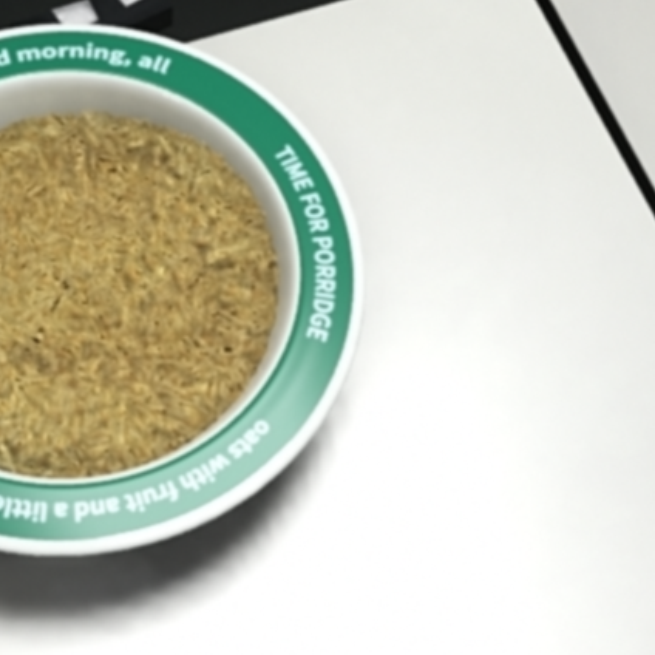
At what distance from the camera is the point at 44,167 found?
0.42 metres

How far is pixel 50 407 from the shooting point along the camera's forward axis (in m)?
0.39

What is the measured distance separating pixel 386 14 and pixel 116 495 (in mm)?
219

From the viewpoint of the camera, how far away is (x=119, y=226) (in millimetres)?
413

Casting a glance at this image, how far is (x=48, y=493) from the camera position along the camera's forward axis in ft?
1.20

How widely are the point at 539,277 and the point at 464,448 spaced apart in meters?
0.07

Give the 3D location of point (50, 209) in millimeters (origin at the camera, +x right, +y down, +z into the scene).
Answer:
(-81, -35, 416)

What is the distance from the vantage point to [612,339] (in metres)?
0.46

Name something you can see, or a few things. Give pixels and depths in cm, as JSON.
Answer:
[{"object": "green-rimmed bowl", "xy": [198, 85], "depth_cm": 42.6}]

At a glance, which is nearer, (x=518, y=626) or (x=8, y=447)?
(x=8, y=447)

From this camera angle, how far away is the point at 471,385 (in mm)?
445

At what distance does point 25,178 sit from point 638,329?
19.8 centimetres

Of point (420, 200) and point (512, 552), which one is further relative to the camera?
point (420, 200)

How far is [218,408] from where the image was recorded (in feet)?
1.29

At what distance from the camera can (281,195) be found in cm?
41.2

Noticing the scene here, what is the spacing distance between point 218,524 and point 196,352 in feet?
0.18

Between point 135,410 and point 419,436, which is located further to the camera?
point 419,436

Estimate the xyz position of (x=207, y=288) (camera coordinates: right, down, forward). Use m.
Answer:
(-0.034, -0.011, 0.407)
